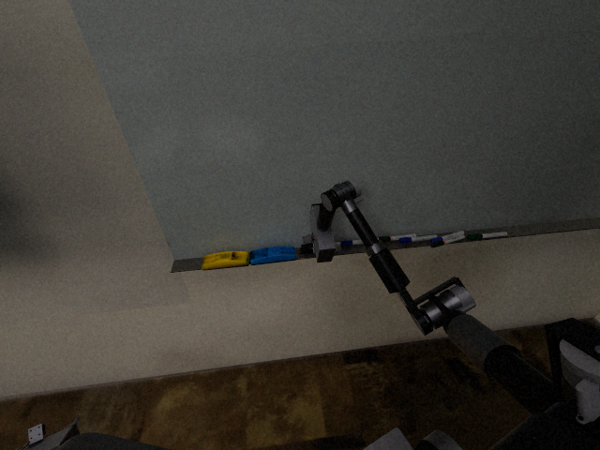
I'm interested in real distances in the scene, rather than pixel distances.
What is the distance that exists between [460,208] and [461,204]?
16 mm

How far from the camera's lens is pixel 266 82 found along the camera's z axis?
0.69 metres

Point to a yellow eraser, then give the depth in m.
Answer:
[210,264], 0.953 m

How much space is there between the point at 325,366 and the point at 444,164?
45.21 inches

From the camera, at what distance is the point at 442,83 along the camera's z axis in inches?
29.50

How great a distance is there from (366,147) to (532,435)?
693 mm

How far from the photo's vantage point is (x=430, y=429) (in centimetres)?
131.9

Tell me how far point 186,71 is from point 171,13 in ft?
0.34

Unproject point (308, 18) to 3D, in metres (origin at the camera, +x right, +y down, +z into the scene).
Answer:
(0.019, -0.432, 0.626)

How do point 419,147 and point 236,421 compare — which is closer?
point 419,147

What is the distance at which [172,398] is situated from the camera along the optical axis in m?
1.43

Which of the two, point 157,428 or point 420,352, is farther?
point 420,352

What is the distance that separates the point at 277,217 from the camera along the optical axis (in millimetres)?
951

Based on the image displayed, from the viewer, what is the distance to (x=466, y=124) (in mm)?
829

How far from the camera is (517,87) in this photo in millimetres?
781

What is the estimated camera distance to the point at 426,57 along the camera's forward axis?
2.313 feet

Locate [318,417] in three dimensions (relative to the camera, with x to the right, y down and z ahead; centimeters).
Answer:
(8.3, 87.4, 136.0)

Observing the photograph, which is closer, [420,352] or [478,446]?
[478,446]
